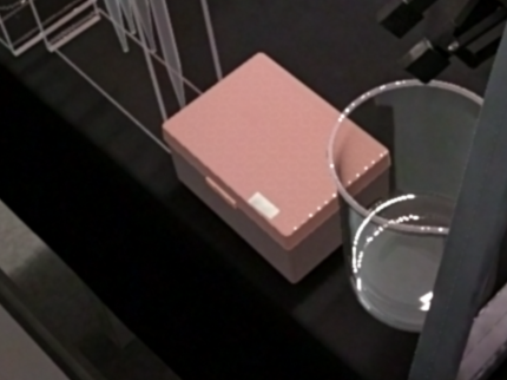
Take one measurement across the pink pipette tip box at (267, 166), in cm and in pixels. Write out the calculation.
True span ≈ 9.6 cm
Opposite edges: (221, 217), (327, 102)
Apparent span = √((327 − 221)² + (217 − 102)²) = 156 px
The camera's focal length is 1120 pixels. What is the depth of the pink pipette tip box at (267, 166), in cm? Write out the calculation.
Depth = focal length × true span / apparent span = 1120 × 9.6 / 156 = 68.9 cm
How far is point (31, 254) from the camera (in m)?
1.57
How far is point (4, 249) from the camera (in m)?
1.59
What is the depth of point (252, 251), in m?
0.68
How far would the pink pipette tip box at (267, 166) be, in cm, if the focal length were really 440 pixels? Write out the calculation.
Depth = focal length × true span / apparent span = 440 × 9.6 / 156 = 27.1 cm
